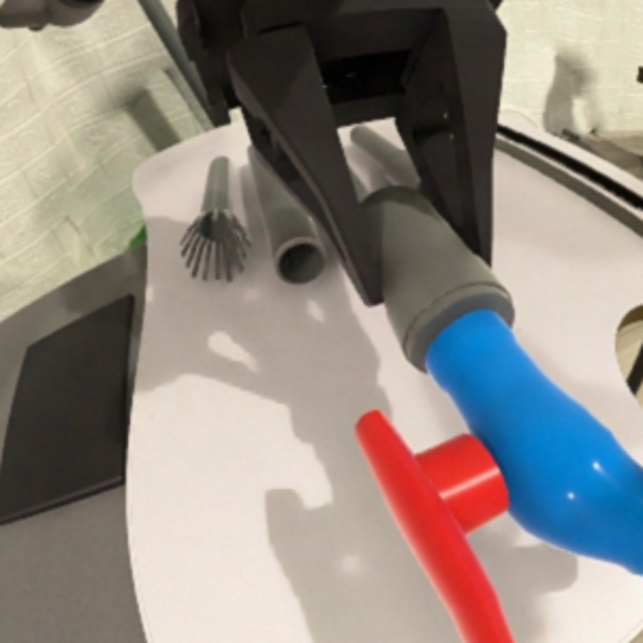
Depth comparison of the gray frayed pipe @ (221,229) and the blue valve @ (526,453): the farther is the gray frayed pipe.
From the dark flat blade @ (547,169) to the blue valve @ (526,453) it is 28cm.
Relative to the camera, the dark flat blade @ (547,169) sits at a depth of 25cm.
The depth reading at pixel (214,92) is 12cm.
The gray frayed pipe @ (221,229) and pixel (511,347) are 22cm apart.
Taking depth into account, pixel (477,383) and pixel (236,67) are 9cm apart.
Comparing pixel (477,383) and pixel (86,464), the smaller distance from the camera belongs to pixel (477,383).
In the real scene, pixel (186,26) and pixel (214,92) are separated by 4cm, point to point.
